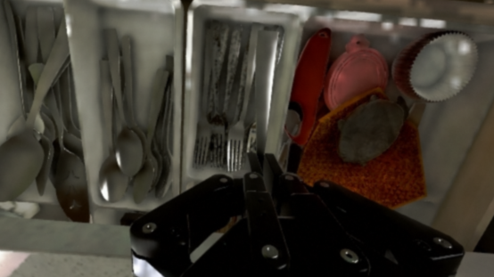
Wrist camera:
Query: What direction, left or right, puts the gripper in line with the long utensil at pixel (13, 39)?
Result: Left
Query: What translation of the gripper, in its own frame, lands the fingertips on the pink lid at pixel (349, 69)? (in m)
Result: 0.128 m right, then 0.072 m up, then 0.120 m forward
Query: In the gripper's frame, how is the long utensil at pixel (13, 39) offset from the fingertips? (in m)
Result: 0.289 m left, then 0.108 m up, then 0.124 m forward
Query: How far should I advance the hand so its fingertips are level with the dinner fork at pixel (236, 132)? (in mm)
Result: Roughly 132 mm
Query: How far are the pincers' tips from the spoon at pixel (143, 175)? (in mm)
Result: Roughly 216 mm
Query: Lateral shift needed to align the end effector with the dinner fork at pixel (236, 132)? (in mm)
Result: 11 mm left
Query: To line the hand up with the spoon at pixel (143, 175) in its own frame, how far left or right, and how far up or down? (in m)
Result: 0.151 m left, then 0.081 m down
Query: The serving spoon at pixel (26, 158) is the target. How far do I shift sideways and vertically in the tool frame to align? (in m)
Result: 0.299 m left, then 0.045 m down
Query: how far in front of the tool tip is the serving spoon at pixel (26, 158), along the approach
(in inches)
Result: Roughly 4.3 in
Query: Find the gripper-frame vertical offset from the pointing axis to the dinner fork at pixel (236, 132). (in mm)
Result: 13 mm down
